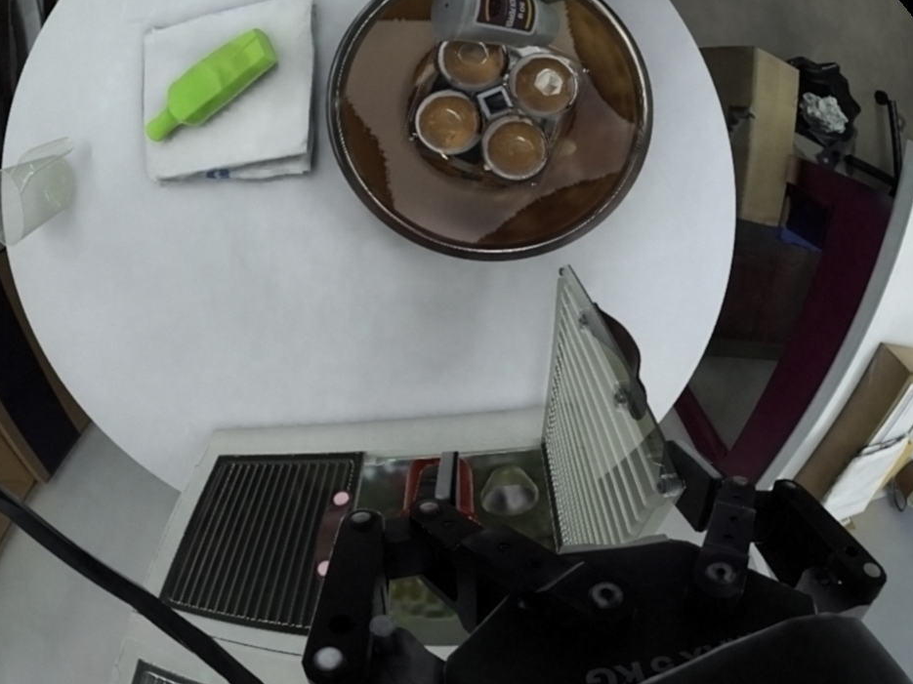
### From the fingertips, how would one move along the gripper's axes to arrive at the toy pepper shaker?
Head 2.5 cm left, 22.1 cm up and 3.6 cm forward.

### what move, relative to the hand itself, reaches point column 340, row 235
14.4 cm left, 11.0 cm up and 18.7 cm forward in the gripper frame.

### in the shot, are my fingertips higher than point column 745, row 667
Yes.

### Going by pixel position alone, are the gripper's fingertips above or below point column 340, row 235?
The gripper's fingertips appear below point column 340, row 235 in the photo.

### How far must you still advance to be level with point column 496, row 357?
24.0 cm.

